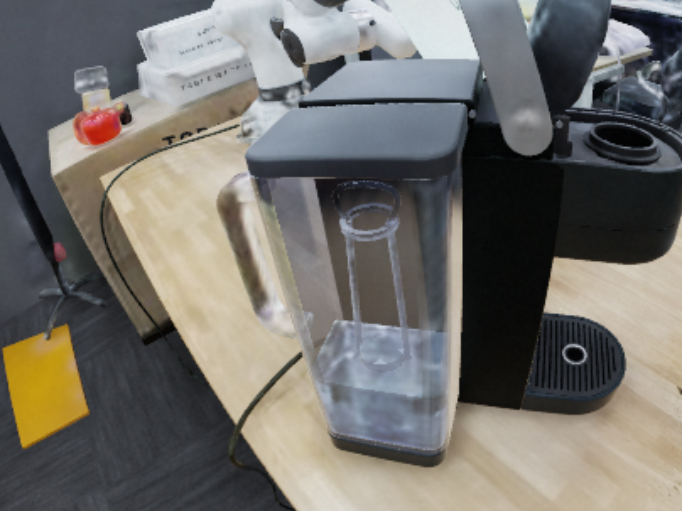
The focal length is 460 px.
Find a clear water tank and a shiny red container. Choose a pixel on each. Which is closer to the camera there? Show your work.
Clear water tank: pixel (365, 373), depth ≈ 33.7 cm
Shiny red container: pixel (95, 125), depth ≈ 116.0 cm
Compare the depths: 33.7 < 116.0
Answer: clear water tank
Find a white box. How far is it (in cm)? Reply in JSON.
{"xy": [215, 75], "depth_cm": 135.2}
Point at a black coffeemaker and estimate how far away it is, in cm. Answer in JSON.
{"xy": [515, 223], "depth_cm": 30.7}
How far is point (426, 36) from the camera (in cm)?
46.9
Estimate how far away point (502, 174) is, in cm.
28.7
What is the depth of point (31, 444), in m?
1.277
